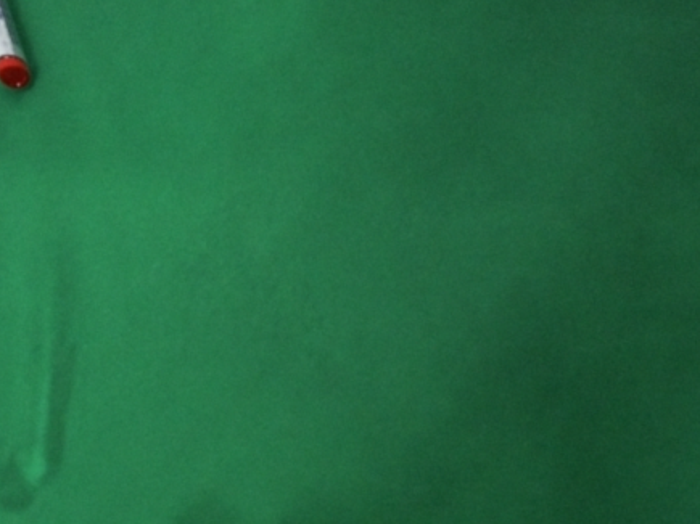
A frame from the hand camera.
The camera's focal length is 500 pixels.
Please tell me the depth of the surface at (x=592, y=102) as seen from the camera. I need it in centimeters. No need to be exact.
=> Approx. 25 cm.
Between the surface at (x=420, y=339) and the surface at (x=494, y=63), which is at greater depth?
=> The surface at (x=494, y=63).
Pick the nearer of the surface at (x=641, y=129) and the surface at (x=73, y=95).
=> The surface at (x=641, y=129).
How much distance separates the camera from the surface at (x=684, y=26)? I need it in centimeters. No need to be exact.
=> Approx. 26 cm.
